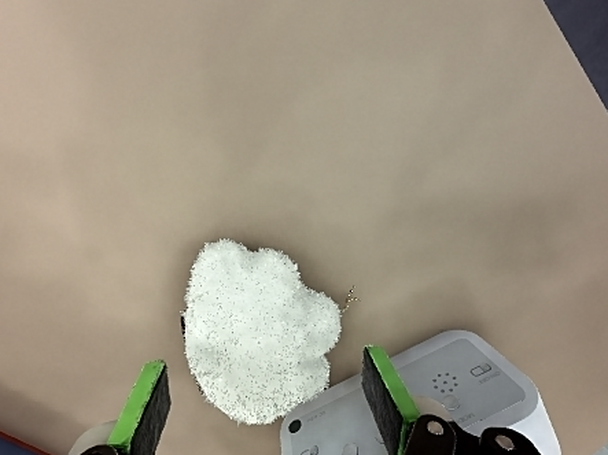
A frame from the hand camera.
**what correction lines the end effector up with the spot at pixel (185, 429)? horizontal and vertical**
5.3 centimetres left, then 8.0 centimetres down

**how much the gripper must go left-right, up-down and front-back for touching the spot at pixel (301, 156)?**
2.0 centimetres right, then 9.1 centimetres up, then 3.4 centimetres forward

**What's the left-right, up-down, front-back correction to get the jaws on the spot at pixel (342, 43)?**
3.9 centimetres right, then 14.2 centimetres up, then 3.4 centimetres forward

**remaining TCP advance to the spot at pixel (185, 429)?**
about 3.4 centimetres

